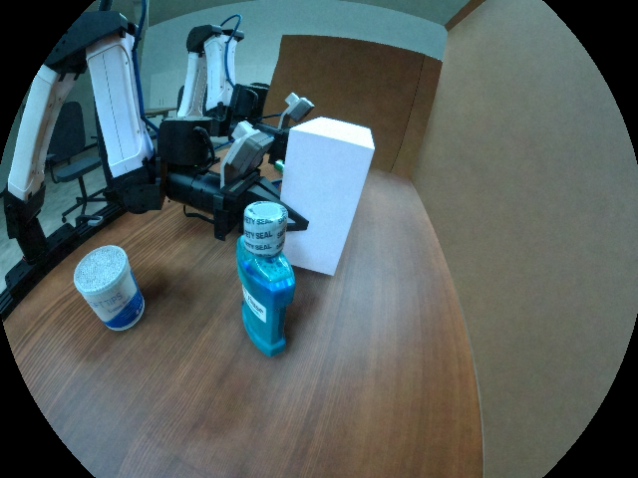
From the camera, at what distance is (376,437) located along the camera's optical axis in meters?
0.167

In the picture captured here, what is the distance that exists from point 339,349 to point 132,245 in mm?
395

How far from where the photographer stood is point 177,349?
0.679ft

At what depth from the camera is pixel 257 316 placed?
19.7 centimetres

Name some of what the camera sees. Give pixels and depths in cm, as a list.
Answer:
- teal mouthwash bottle (259, 301): 17.3 cm
- round jar (116, 309): 17.7 cm

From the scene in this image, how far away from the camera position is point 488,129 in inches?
13.65

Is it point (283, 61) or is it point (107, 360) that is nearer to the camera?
point (107, 360)

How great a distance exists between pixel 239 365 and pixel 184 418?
9.0cm

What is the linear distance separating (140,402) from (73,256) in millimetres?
331

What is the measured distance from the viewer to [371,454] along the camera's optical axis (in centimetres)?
15.0

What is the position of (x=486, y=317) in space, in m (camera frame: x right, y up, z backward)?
(0.256, -0.119, -0.263)

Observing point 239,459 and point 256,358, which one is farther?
point 256,358

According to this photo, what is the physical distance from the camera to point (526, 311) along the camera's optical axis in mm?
184

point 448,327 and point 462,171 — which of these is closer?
point 448,327

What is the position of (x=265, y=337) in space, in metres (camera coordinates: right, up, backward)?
(-0.054, -0.099, -0.210)

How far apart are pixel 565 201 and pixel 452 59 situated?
783 mm

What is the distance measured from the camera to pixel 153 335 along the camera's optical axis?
20.9 centimetres

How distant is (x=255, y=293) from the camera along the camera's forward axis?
171 millimetres
